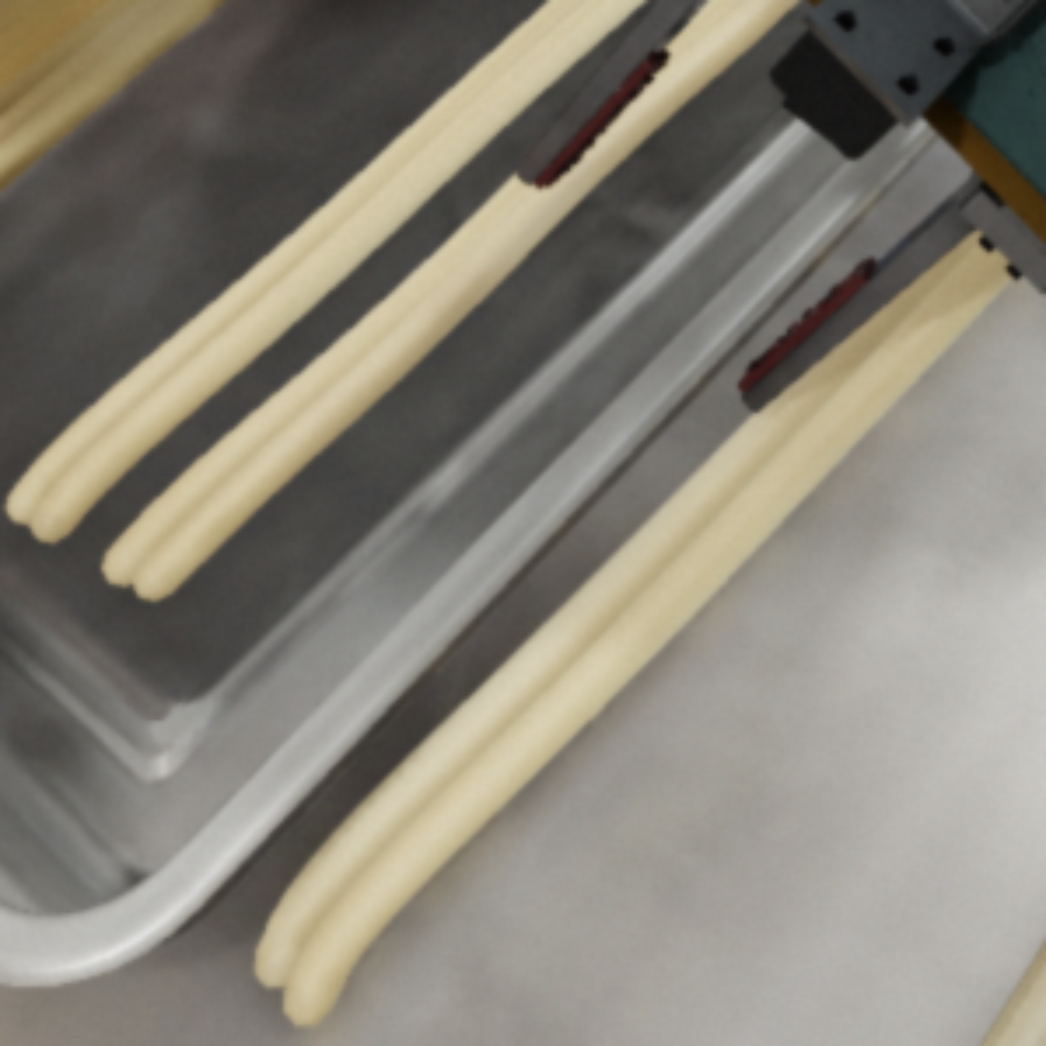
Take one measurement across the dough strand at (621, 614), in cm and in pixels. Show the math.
Actual span ≈ 2.2 cm
Edges: (588, 582), (660, 650)
Apparent span = √((660 - 588)² + (650 - 582)²) = 99 px
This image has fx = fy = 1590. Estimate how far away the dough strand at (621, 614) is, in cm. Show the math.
Distance from the camera = focal length × actual span / apparent span = 1590 × 2.2 / 99 = 35.3 cm
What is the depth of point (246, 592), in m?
0.375
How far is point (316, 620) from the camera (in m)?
0.369
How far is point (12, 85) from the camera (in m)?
0.492
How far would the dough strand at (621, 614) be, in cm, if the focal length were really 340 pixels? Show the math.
Distance from the camera = focal length × actual span / apparent span = 340 × 2.2 / 99 = 7.6 cm
